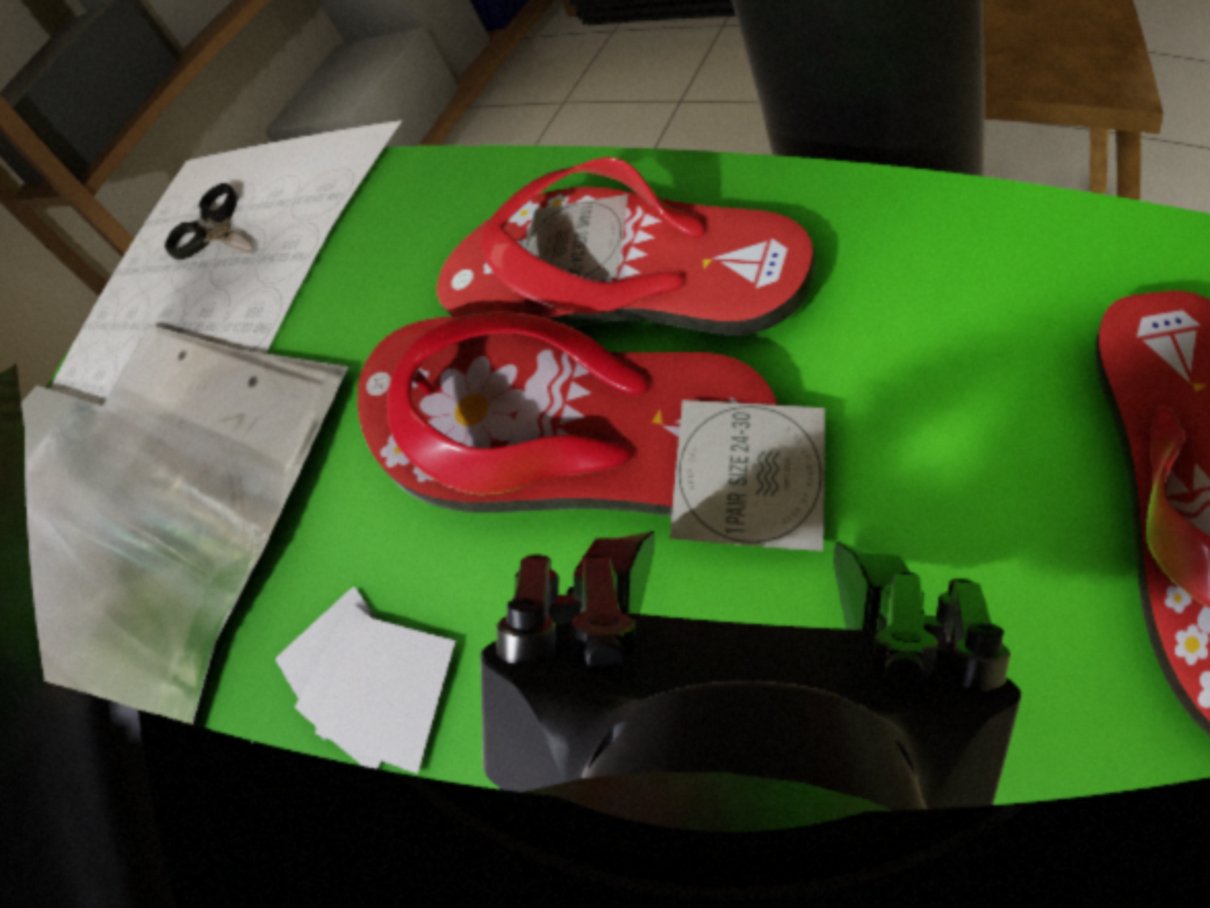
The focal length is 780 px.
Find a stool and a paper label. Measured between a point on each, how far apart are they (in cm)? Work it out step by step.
Stool: pixel (1064, 81), depth ≈ 75.9 cm
Paper label: pixel (756, 495), depth ≈ 24.9 cm
Offset across the image ≈ 56.9 cm
Depth offset = 75.9 - 24.9 = 51.0 cm
Straight-line distance = √(offset across the image² + depth offset²) = √(56.9² + 51.0²) = 76.4 cm
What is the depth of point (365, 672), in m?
0.259
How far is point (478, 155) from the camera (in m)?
0.418
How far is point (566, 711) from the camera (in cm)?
11.0
